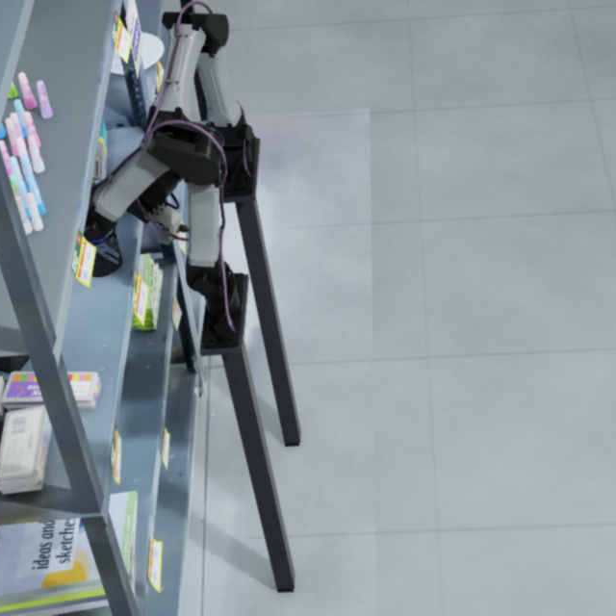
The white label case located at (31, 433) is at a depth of 2.40 m.
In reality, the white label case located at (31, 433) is 0.08 m wide.
